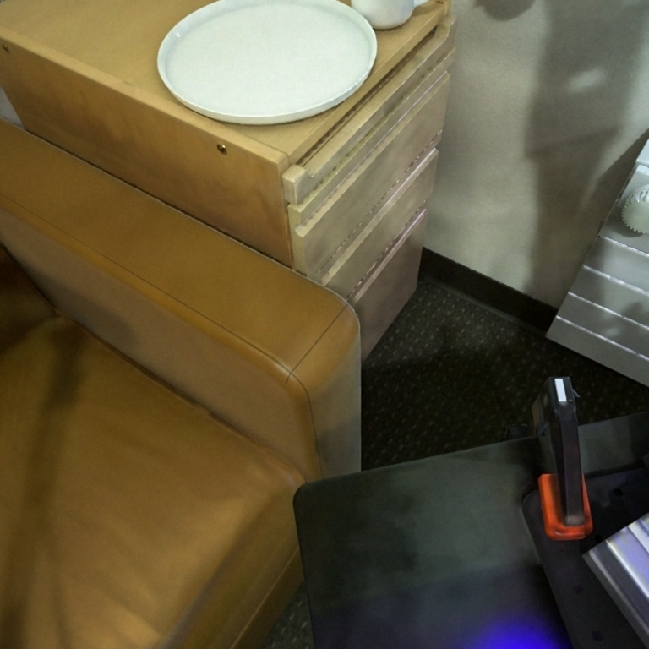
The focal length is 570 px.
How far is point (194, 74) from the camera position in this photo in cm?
68.2

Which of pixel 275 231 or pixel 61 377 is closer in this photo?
pixel 275 231

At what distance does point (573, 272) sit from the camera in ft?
3.670

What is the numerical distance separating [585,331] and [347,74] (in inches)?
25.95

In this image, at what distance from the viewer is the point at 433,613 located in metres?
0.357

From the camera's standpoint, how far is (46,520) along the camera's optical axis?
2.183 feet

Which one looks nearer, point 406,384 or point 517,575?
point 517,575

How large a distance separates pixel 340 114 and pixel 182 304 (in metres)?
0.297

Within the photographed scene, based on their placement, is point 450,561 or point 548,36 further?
point 548,36

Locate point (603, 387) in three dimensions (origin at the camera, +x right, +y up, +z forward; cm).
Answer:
(60.3, -13.6, 122.4)

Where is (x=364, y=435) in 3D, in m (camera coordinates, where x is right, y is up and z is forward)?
(0.084, -0.233, 1.188)

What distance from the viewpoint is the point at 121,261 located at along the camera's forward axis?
1.905 ft

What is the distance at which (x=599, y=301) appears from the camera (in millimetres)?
966

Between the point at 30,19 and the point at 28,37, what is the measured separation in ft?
0.156

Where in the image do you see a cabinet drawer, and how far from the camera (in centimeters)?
[401, 200], 92.4 centimeters

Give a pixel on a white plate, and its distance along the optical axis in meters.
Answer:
(260, 85), 0.665 meters

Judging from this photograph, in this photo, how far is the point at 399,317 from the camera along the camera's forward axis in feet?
4.420

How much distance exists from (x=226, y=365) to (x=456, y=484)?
0.270m

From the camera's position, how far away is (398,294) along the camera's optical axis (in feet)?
3.886
